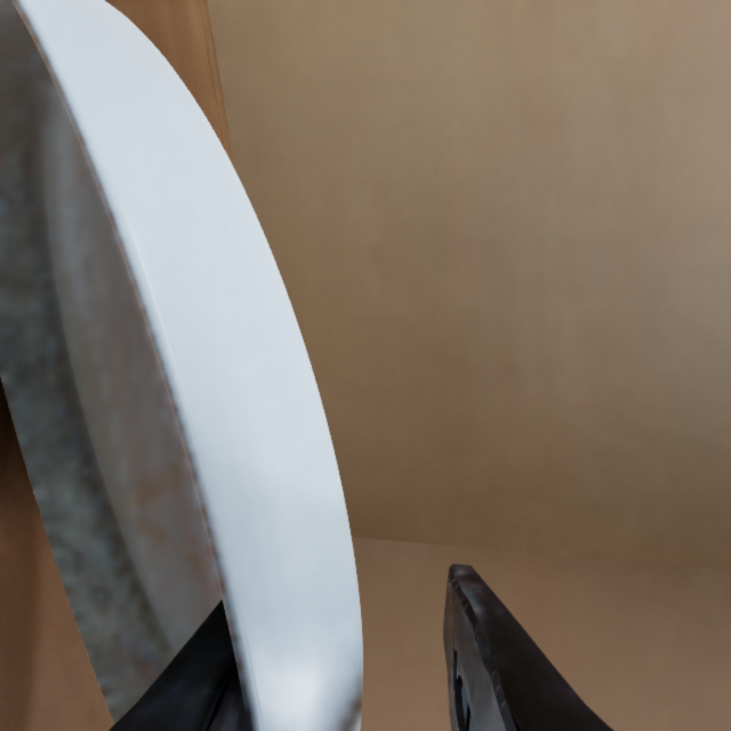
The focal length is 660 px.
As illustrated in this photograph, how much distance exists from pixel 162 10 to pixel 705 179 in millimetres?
316

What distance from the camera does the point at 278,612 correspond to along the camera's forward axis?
6.7 cm

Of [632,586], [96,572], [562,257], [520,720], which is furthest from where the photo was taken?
[632,586]

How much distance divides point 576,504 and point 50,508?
447 mm

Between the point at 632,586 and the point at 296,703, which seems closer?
the point at 296,703

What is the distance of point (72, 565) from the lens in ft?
0.686

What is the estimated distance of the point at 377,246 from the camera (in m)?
0.444

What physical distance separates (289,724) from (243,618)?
16 mm

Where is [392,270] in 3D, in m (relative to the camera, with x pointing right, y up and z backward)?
(0.018, 0.066, -0.452)

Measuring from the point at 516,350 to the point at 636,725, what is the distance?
11.44 inches

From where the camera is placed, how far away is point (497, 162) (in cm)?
40.2

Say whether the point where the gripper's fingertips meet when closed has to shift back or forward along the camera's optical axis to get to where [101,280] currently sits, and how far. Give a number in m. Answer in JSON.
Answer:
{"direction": "forward", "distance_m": 0.054}

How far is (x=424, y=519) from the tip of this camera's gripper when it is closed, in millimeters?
504

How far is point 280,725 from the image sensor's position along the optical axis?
6.8 cm

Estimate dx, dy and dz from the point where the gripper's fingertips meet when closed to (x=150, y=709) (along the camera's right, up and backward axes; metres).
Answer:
(-0.020, 0.001, 0.036)

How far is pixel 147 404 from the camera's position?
14.4 centimetres

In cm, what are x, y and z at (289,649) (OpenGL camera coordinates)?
(-0.8, -3.0, -6.8)

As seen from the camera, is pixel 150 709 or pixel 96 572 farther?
pixel 96 572

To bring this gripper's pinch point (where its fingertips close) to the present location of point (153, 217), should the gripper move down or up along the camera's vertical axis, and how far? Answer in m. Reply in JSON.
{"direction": "up", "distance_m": 0.049}

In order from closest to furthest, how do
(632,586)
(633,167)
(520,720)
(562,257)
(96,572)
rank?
(520,720), (96,572), (633,167), (562,257), (632,586)

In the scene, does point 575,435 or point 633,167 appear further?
point 575,435

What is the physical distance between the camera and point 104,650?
0.196 m

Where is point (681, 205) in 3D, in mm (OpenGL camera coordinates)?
(194, 99, -403)

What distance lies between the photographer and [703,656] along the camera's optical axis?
0.520 m

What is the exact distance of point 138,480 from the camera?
0.558ft

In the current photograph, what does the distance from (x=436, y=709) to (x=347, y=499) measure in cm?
18.1

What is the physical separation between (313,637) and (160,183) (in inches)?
2.02
